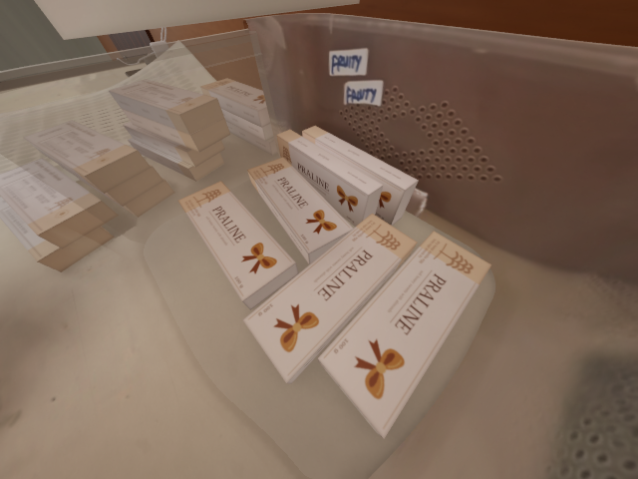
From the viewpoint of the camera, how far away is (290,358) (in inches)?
5.15

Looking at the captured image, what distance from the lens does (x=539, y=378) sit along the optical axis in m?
0.10

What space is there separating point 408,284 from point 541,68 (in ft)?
0.52

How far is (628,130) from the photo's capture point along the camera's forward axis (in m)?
0.11

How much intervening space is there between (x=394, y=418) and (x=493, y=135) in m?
0.20

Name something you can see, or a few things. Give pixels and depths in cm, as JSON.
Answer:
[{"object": "praline box", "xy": [278, 325], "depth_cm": 14.3}, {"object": "flat box", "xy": [230, 224], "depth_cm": 20.2}, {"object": "white box", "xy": [390, 205], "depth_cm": 20.4}]

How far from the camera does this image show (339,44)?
0.20 meters

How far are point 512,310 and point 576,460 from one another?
10.9 cm

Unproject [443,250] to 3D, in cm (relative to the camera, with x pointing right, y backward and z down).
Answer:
(10.9, -17.7, 1.0)

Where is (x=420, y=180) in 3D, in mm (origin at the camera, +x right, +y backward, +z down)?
(107, -212, -63)

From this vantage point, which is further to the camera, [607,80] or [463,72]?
[463,72]

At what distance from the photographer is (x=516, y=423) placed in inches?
3.48

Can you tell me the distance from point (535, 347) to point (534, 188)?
0.11 m

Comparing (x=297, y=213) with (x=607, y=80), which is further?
(x=297, y=213)

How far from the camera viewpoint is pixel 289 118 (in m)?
0.28

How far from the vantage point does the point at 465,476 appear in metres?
0.09

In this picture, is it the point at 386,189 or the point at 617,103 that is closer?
the point at 617,103

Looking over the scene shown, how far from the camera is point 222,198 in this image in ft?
0.74
